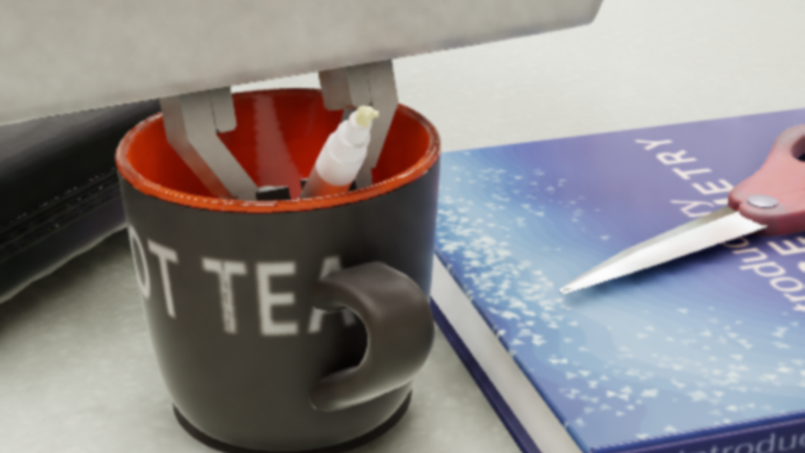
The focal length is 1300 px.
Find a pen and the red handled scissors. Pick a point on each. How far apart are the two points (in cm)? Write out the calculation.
Pen: at (350, 150), depth ≈ 31.0 cm
Red handled scissors: at (781, 190), depth ≈ 44.1 cm
Offset across the image ≈ 14.6 cm
Depth offset = 44.1 - 31.0 = 13.1 cm
Total distance = sqrt(offset across the image^2 + depth offset^2) = sqrt(14.6^2 + 13.1^2) = 19.6 cm
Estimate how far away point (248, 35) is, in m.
0.328
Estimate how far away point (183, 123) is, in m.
0.332
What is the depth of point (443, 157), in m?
0.501
